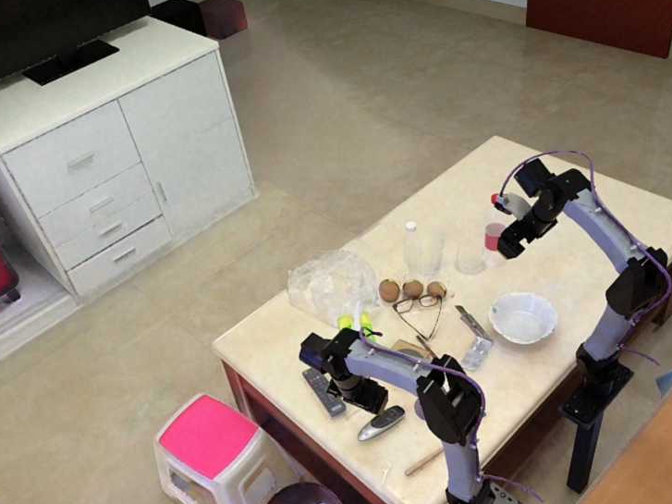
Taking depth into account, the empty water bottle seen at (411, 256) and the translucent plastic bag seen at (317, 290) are 0.29 m apart.
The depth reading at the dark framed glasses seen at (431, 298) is 1.85 m.
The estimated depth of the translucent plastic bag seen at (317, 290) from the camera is 1.88 m.
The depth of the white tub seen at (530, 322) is 1.76 m.
